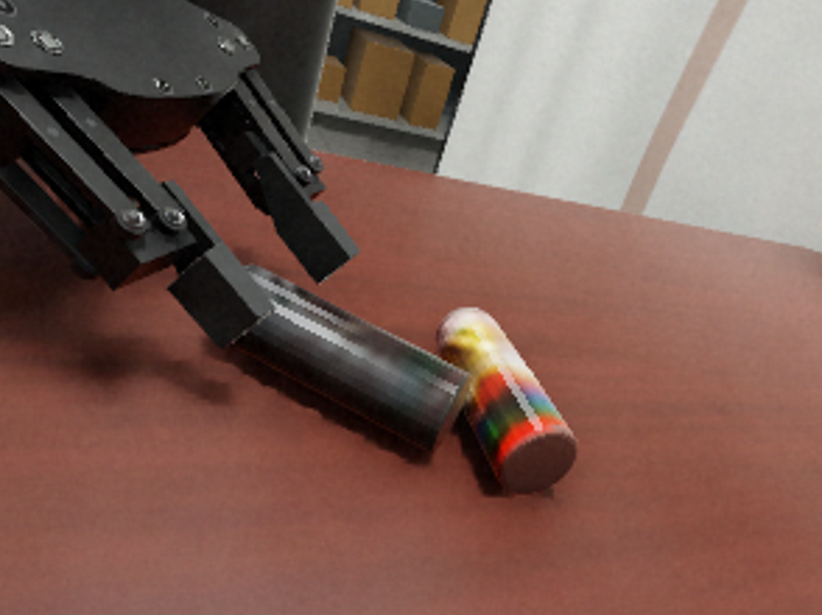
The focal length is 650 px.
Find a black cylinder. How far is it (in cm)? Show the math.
Pixel: (406, 409)
Endpoints: (355, 365), (456, 416)
Size in pixels = √((456 - 355)² + (416 - 365)²) = 113 px
Actual size ≈ 2.9 cm
Distance = focal length × actual size / size in pixels = 650 × 2.9 / 113 = 16.7 cm
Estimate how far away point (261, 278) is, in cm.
17.2
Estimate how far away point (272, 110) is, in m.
0.20
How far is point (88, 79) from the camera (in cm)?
13.7
